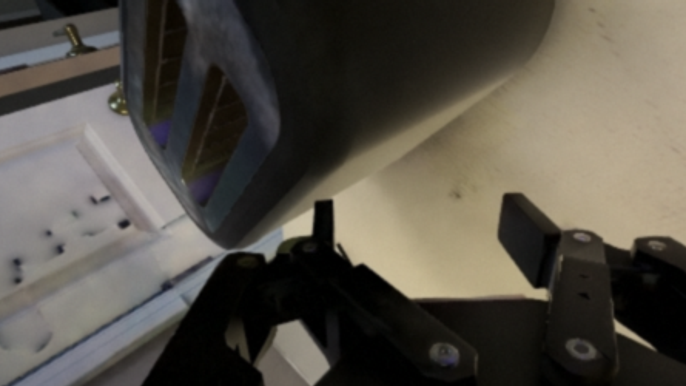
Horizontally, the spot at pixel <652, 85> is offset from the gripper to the right.
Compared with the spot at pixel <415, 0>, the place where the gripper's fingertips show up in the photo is lower.
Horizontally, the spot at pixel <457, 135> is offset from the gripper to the right.
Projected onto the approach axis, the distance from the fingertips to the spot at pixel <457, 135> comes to 167mm.
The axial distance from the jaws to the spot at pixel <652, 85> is 72mm.
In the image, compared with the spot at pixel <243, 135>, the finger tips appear lower.
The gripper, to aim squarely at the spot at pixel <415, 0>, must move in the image up.
